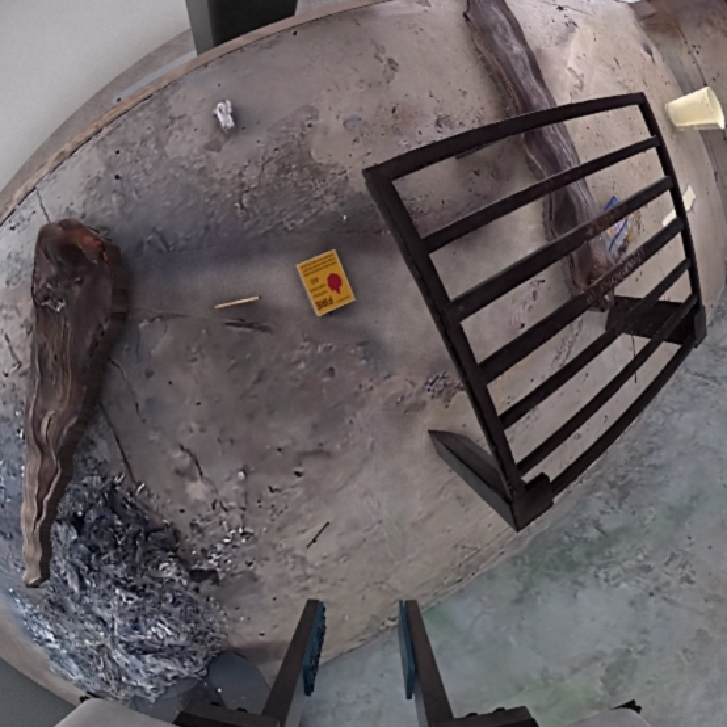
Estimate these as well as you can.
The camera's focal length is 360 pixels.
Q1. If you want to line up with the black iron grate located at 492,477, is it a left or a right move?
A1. For the black iron grate located at 492,477, it's right.

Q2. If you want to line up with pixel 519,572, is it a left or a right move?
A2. For pixel 519,572, it's right.

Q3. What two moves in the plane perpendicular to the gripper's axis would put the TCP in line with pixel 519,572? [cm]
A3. To line the gripper up with pixel 519,572 in its own frame, it should move 21 cm right and 13 cm down.

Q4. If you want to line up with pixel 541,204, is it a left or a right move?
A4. For pixel 541,204, it's right.

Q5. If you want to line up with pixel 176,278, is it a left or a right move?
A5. For pixel 176,278, it's left.

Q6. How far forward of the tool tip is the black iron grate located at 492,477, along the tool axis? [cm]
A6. Roughly 13 cm.

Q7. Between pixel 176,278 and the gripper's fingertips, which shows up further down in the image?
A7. In the image, the gripper's fingertips appear further down.

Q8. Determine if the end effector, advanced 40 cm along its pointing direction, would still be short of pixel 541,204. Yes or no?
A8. No.

